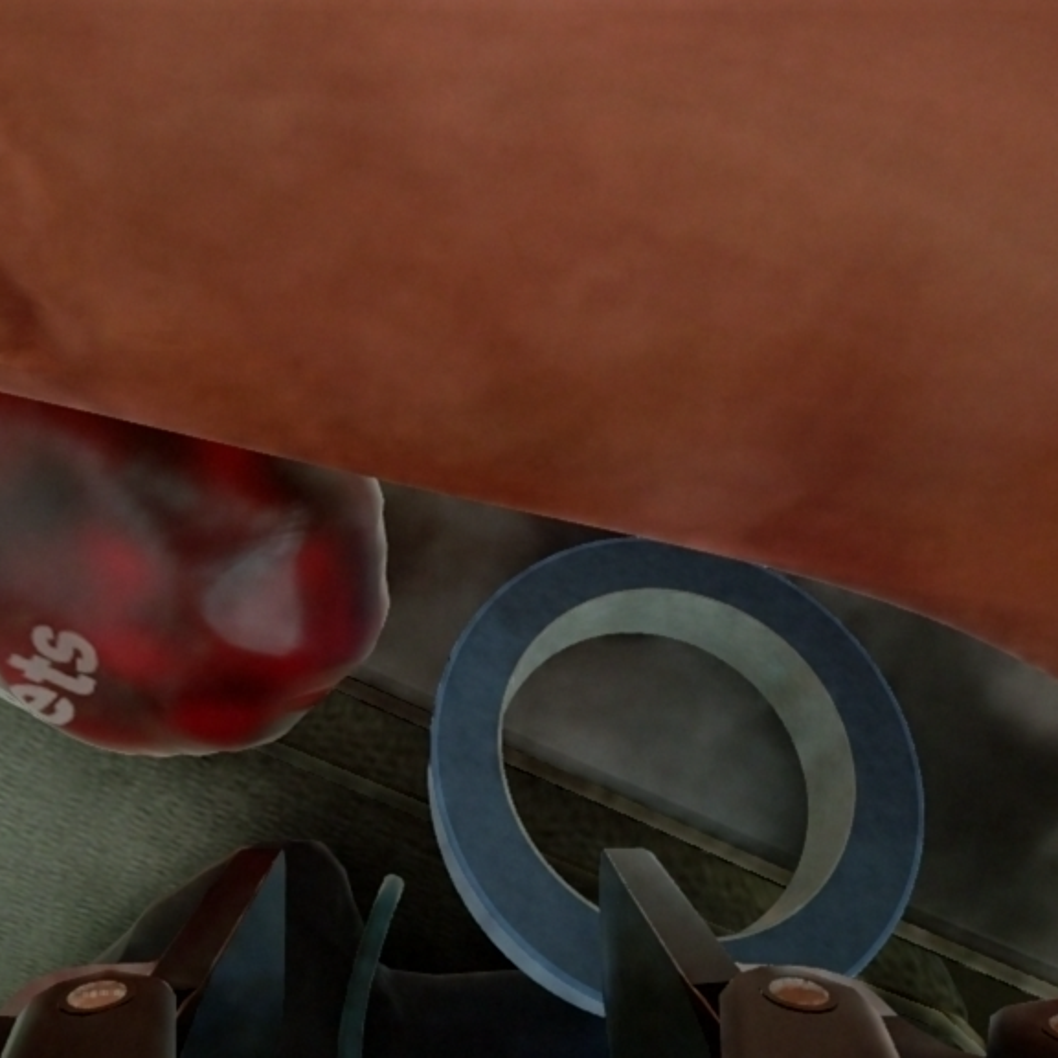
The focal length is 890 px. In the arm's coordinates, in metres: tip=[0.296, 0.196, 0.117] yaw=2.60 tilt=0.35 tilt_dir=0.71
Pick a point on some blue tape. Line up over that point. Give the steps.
Blue tape: at (671, 585)
Where the gripper would land: (488, 633)
Offset right in the image ~ 0.043 m
Offset up in the image ~ 0.008 m
Image right, in the arm's axes = (cos(yaw), sin(yaw)) = (cos(2.60), sin(2.60)) = (-0.857, 0.516)
Image up, in the arm's axes = (-sin(yaw), cos(yaw)) = (-0.516, -0.857)
Move = offset right * image right + offset up * image up = 0.043 * (-0.857, 0.516) + 0.008 * (-0.516, -0.857) = (-0.041, 0.015) m
Target = tip + move = (0.296, 0.196) + (-0.041, 0.015) = (0.255, 0.211) m
Length of the move = sqrt((-0.041)**2 + 0.015**2) = 0.044 m
Lined up to begin with (within 0.02 m)? 0.044 >= 0.02, so no
